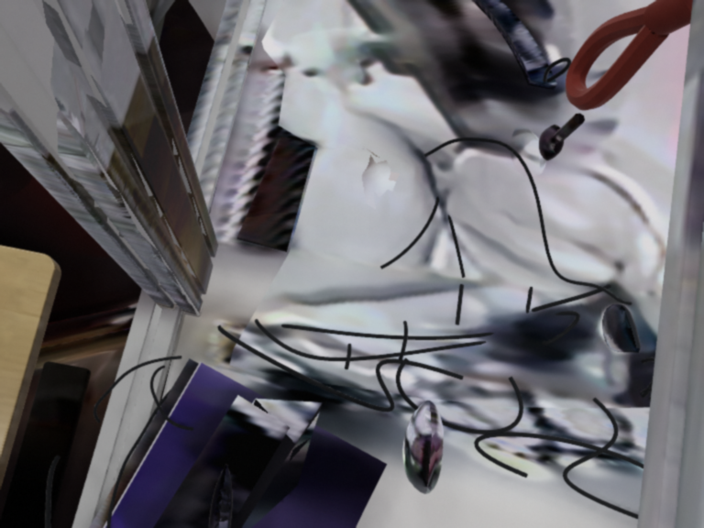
viewer distance to the dark rectangular panel at <274, 219>: 0.7 m
estimated depth of the spot at pixel <97, 268>: 1.4 m
the spot at pixel <44, 345> camera distance: 1.3 m
